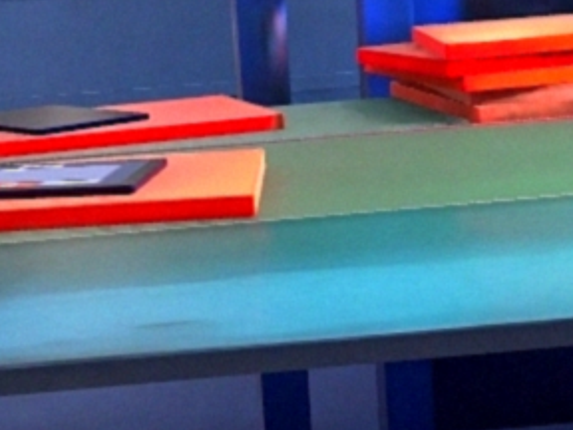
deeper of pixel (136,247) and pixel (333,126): pixel (333,126)
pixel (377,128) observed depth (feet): 6.3
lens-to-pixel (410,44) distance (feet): 7.1
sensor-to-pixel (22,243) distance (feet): 4.3
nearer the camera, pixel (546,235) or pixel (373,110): pixel (546,235)
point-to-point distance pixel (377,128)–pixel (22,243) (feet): 2.3
